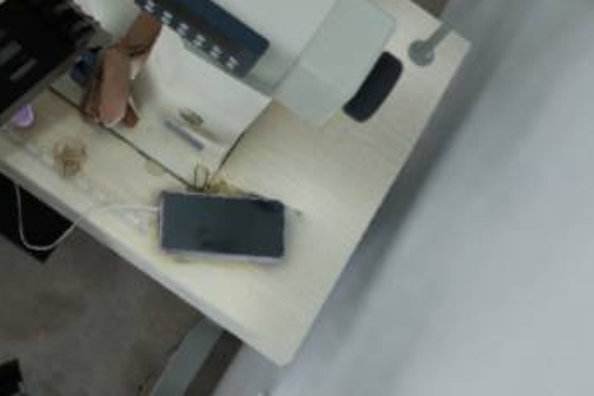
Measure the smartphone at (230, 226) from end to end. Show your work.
Real size ≈ 16.2 cm
Endpoints: (158, 222), (285, 229)
Size in the image = √((285 − 158)² + (229 − 222)²) = 127 px
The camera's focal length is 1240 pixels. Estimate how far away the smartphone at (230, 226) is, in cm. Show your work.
Depth = focal length × real size / size in the image = 1240 × 16.2 / 127 = 158.2 cm
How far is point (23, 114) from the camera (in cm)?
152.3
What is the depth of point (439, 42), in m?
1.723
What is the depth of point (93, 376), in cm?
222.4
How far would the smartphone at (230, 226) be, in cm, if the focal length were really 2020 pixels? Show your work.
Depth = focal length × real size / size in the image = 2020 × 16.2 / 127 = 257.7 cm
